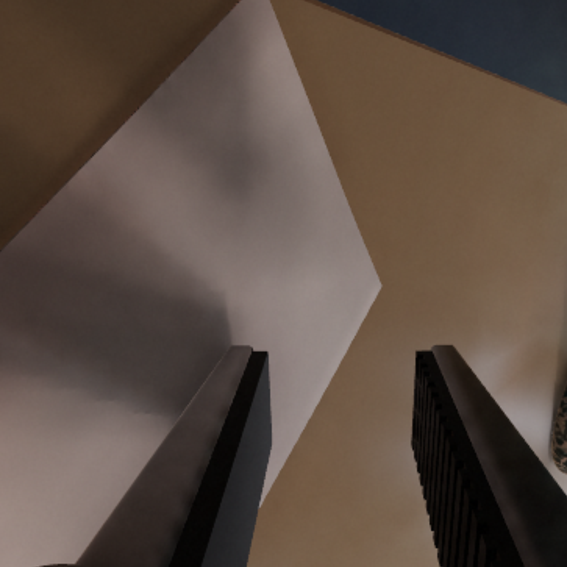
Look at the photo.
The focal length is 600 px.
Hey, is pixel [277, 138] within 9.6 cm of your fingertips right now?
Yep
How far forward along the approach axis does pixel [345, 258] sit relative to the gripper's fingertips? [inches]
1.4 in
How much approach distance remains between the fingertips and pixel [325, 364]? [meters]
0.029 m
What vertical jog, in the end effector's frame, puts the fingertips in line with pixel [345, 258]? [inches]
Up: 0.8 in
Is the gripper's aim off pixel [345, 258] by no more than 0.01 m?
Nope
